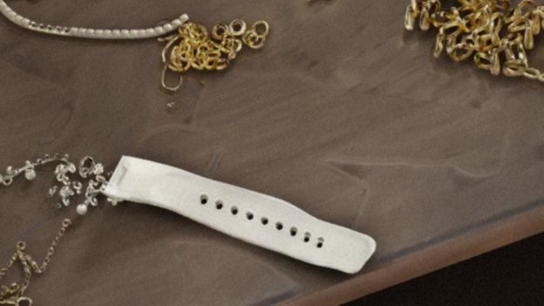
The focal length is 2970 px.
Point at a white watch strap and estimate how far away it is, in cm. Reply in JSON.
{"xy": [160, 188], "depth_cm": 122.9}
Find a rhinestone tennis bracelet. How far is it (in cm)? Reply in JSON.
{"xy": [37, 28], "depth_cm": 128.5}
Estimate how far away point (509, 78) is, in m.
1.219
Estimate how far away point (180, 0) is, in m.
1.275
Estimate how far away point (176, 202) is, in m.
1.227
